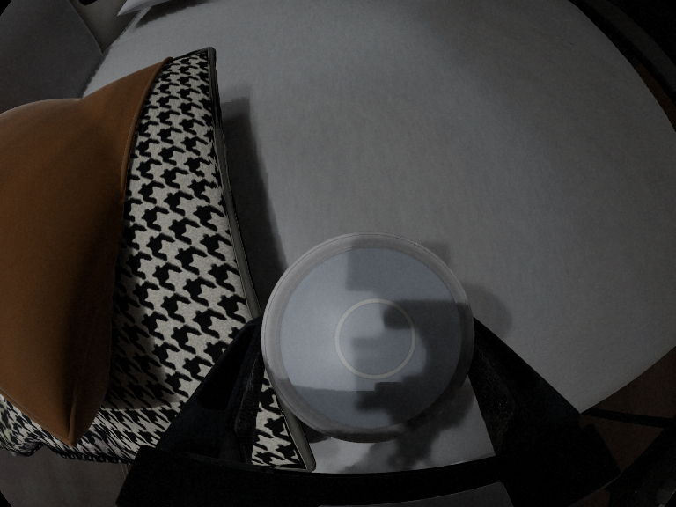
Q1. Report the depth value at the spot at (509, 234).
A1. Approx. 30.9 cm.

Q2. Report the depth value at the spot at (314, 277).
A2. Approx. 9.4 cm.

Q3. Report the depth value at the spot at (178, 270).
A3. Approx. 19.2 cm.

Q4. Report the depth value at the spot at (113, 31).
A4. Approx. 44.1 cm.

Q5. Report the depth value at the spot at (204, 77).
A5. Approx. 25.0 cm.

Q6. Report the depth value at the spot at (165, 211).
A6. Approx. 19.8 cm.

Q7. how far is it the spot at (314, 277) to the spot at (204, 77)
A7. Approx. 29.2 cm.

